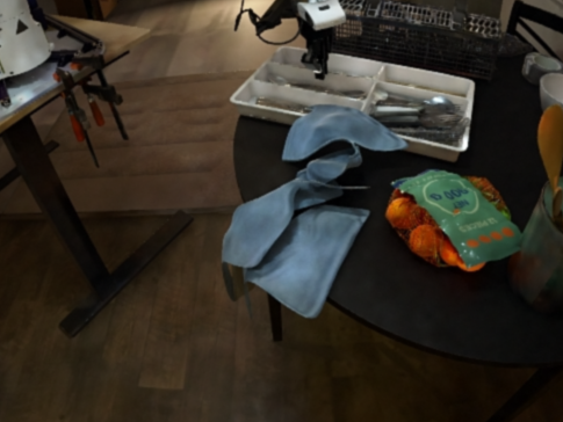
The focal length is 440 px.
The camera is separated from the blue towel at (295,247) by 0.68m.
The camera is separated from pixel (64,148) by 2.13m.
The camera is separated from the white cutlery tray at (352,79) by 0.97m.
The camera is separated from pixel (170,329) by 1.40m.
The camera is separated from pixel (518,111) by 0.92m.
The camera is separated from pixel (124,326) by 1.41m.
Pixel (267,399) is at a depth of 1.23m.
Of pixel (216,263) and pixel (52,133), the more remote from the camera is pixel (52,133).
